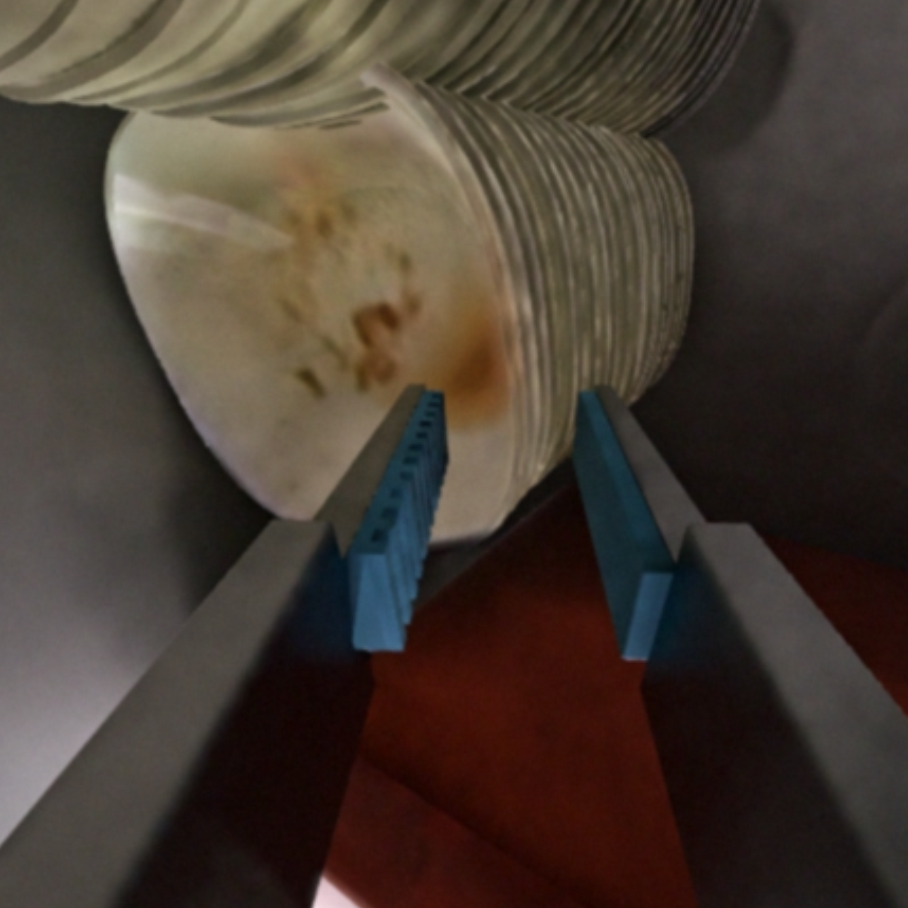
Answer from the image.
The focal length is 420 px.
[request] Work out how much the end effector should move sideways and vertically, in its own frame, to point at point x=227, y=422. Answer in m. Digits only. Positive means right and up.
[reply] -0.111, -0.034
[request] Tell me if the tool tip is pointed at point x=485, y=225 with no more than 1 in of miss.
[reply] nope
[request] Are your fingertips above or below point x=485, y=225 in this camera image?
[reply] below
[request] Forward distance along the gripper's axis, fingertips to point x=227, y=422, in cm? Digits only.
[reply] 7.0
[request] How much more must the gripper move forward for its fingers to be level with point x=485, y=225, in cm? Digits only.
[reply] 1.2
